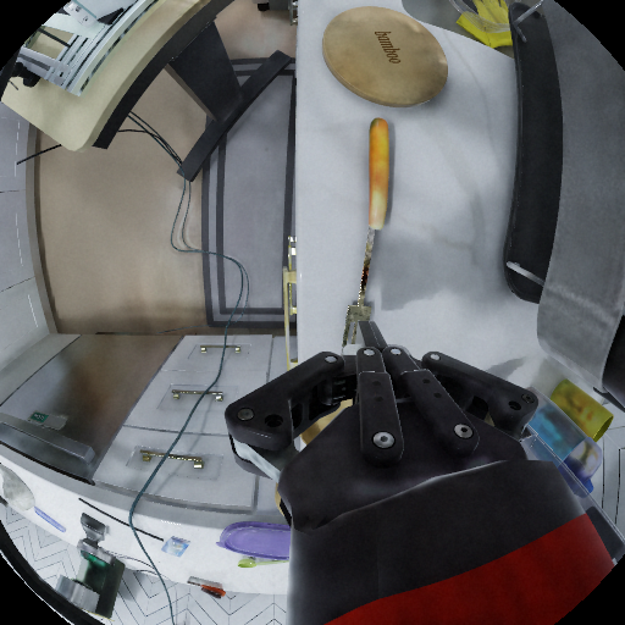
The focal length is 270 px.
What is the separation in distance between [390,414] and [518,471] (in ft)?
0.152

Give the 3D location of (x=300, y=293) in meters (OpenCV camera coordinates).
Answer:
(-0.008, -0.014, 0.196)

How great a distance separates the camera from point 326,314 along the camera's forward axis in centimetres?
20.3

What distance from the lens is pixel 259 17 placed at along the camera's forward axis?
2.228 ft

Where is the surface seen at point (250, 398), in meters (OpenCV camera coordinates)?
(-0.021, 0.030, 0.090)

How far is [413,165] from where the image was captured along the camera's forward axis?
16.6cm

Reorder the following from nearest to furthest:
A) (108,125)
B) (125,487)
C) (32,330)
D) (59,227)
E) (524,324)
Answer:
(524,324)
(108,125)
(125,487)
(32,330)
(59,227)

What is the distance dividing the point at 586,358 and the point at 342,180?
0.197m

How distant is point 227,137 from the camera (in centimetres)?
90.2

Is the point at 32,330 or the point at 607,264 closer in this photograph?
the point at 607,264

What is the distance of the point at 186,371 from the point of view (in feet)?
2.651

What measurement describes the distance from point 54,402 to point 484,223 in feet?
3.675

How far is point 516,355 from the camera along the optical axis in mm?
237

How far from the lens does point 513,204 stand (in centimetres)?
16.8

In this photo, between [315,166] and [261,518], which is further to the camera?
[261,518]

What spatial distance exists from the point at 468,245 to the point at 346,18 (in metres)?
0.202

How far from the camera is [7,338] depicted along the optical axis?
0.690 meters
